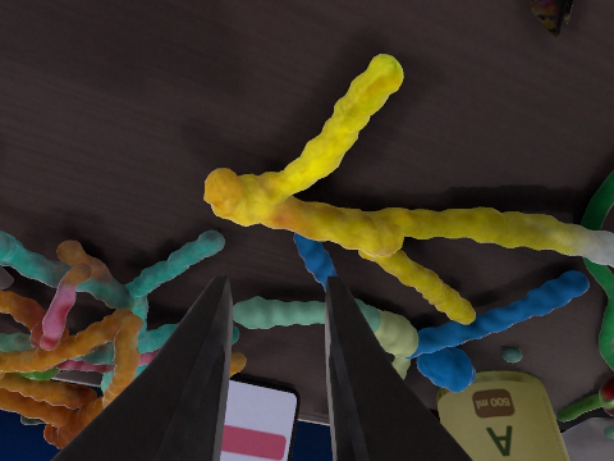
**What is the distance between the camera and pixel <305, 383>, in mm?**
The camera is 274 mm from pixel <305, 383>.

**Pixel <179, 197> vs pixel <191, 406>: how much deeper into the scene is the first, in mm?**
Approximately 90 mm.

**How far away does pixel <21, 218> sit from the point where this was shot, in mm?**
Pixel <21, 218> sits about 168 mm away.

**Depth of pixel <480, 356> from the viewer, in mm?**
Looks like 240 mm.

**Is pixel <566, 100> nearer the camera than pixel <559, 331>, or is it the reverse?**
I'd say pixel <566, 100>.

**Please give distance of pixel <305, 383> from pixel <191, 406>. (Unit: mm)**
Best guess: 219 mm.

